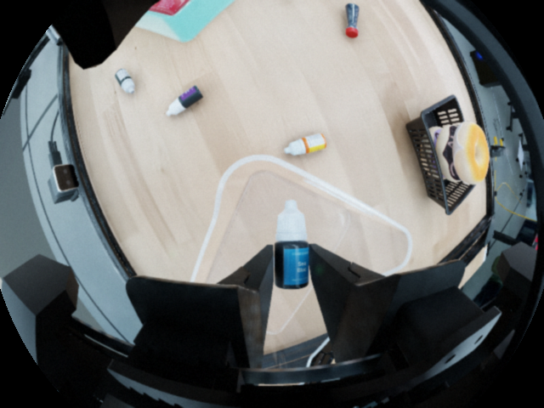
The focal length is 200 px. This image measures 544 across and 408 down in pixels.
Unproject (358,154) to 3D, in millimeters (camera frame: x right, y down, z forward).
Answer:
(110, -64, 229)

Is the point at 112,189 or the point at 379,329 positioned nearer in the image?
the point at 379,329

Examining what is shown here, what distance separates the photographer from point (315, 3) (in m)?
0.177

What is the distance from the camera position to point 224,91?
0.201 meters

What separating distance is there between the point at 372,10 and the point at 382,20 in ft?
0.082

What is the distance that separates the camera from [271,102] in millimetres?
209

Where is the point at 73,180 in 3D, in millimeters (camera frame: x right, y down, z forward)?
(-286, -34, 178)

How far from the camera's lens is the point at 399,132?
227 mm

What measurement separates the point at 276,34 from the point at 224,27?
0.070m

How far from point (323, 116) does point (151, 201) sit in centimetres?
24.1

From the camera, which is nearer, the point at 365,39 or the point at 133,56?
the point at 133,56

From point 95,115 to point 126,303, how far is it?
5.737 ft

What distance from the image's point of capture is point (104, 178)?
0.206 meters

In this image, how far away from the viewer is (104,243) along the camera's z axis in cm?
21.0

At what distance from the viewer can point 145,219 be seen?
22.4 cm

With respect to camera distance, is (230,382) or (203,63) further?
(203,63)

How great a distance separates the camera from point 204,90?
0.651 feet
